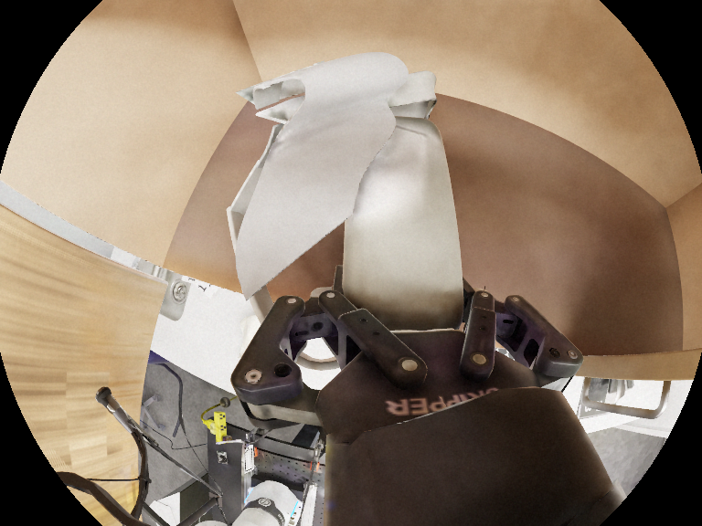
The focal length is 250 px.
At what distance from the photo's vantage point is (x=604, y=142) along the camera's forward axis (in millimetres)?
217

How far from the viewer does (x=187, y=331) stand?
2.353 ft

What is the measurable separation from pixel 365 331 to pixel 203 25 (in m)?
0.352

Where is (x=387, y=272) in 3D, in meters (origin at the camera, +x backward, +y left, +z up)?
(-0.119, -0.017, -0.005)

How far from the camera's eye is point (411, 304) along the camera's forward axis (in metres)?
0.114

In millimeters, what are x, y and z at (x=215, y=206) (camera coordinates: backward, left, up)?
(-247, 152, 63)

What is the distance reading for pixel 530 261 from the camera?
20.9 cm

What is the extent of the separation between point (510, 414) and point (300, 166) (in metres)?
0.133

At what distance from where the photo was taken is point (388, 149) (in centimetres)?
14.0

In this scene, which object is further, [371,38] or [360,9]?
[371,38]

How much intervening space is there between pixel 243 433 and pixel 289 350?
0.808 meters

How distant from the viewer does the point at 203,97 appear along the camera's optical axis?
0.216m

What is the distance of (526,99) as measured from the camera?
235 mm

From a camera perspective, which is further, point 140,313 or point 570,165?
point 570,165

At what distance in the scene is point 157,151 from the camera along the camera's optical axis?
184 mm

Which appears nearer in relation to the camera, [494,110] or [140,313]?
[140,313]

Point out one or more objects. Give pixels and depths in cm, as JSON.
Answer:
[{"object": "headset", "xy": [345, 128], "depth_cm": 13.0}]

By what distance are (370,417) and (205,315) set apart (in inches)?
33.31
